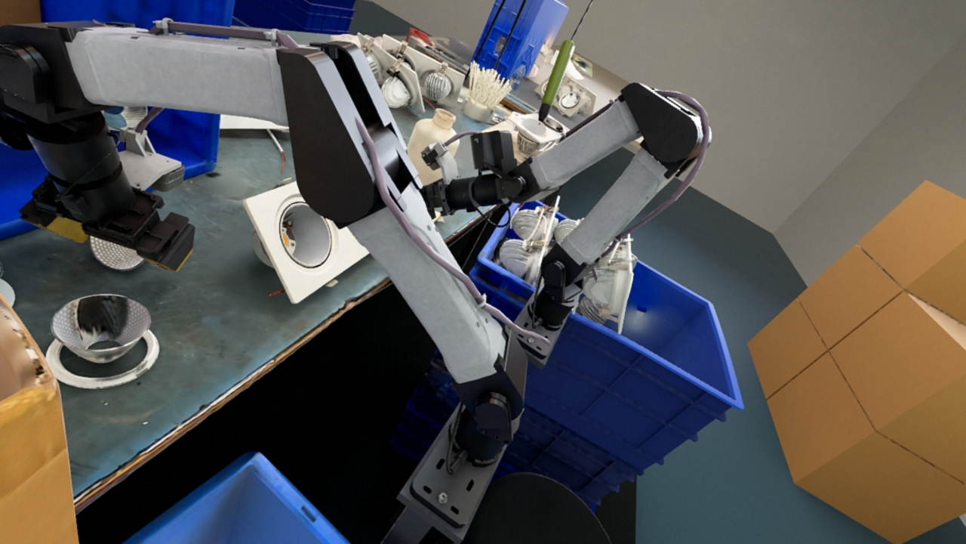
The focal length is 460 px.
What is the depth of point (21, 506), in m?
0.234
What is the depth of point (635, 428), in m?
1.081
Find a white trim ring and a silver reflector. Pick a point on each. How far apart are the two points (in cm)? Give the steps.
White trim ring: pixel (129, 375), depth ≈ 45.8 cm
Silver reflector: pixel (133, 321), depth ≈ 48.2 cm
Offset across the image ≈ 5.4 cm
Depth offset = 48.2 - 45.8 = 2.4 cm
Distance = sqrt(offset across the image^2 + depth offset^2) = sqrt(5.4^2 + 2.4^2) = 5.9 cm
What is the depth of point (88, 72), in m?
0.350
